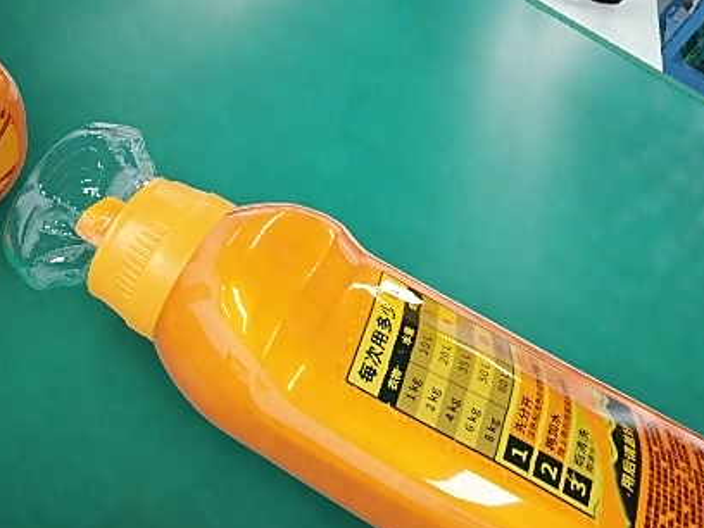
Which is farther away in this picture, the clear cap @ (x=111, y=154) or the spot at (x=432, y=62)?
the spot at (x=432, y=62)
Depth of the spot at (x=502, y=276) from the viewer?
33.6 centimeters
what depth is the spot at (x=180, y=111) at
31.8 centimeters
How far back from the lens is the spot at (x=554, y=311)?
33.5 centimeters
